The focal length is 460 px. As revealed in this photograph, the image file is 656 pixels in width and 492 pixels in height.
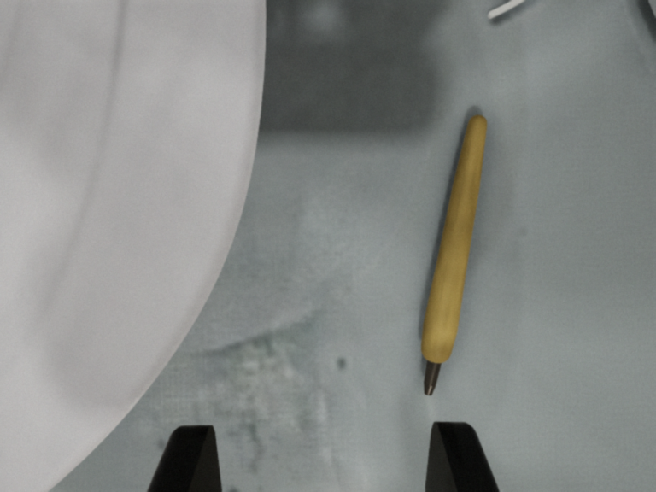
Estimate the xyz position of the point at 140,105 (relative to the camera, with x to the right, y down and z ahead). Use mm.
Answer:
(-50, -38, 124)

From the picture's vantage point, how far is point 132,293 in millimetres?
122

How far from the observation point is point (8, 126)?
12.5 centimetres

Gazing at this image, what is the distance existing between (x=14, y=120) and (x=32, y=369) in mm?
67

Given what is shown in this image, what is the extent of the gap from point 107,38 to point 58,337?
0.081 meters

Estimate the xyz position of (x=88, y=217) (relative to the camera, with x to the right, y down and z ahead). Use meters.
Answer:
(-0.064, -0.008, 0.123)

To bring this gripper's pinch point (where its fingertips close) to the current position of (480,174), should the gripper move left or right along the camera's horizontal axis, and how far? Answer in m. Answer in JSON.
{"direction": "right", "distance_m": 0.070}

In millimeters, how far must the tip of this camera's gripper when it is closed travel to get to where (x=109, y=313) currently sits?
70

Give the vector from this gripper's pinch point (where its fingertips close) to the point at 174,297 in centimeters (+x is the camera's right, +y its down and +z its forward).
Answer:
(-4.0, -2.5, 3.6)

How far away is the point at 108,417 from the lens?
121 millimetres

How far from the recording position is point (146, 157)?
4.87 inches

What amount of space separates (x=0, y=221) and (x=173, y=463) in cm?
9.2

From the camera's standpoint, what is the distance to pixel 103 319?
0.400 ft

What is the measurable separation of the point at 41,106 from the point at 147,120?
29 millimetres

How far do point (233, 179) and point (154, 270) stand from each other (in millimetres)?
32

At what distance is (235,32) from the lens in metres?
0.125

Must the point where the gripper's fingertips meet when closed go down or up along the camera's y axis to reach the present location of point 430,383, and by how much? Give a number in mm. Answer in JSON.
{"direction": "down", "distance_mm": 25}

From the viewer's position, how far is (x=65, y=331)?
0.400 ft

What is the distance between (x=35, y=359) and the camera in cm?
12.2

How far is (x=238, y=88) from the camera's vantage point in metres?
0.124

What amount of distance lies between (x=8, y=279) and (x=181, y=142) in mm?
59

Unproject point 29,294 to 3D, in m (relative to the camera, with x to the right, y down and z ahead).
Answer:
(-0.079, 0.013, 0.123)
